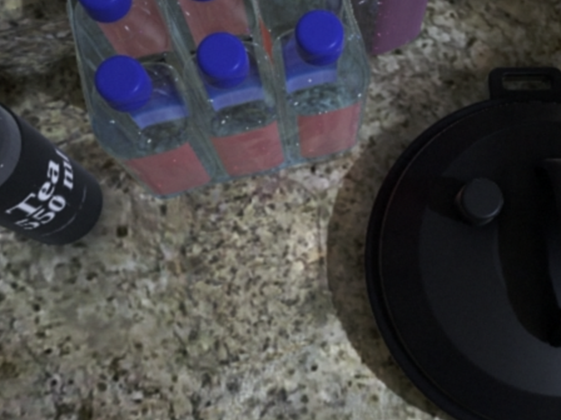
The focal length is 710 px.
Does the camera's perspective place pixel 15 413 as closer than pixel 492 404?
No

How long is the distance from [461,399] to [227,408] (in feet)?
0.604

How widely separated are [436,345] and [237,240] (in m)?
0.189

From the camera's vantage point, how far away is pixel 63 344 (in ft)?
1.928

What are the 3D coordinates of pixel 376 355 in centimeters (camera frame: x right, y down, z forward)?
(7.7, 11.8, 57.0)

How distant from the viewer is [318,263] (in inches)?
23.16

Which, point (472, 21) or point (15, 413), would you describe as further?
point (472, 21)

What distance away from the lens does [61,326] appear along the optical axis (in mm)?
591

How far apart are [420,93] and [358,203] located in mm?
113

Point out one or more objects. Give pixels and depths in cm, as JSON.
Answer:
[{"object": "black domed lid", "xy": [554, 293], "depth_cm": 48.4}]

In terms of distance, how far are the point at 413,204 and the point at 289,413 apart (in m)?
0.193

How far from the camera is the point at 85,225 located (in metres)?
0.584

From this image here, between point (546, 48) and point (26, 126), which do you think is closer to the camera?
point (26, 126)

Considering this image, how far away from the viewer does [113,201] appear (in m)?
0.610

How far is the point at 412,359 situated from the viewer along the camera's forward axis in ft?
1.710

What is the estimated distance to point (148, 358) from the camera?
0.581m

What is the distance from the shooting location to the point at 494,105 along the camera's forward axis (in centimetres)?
56.1

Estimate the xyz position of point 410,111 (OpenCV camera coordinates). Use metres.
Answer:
(0.113, -0.086, 0.611)
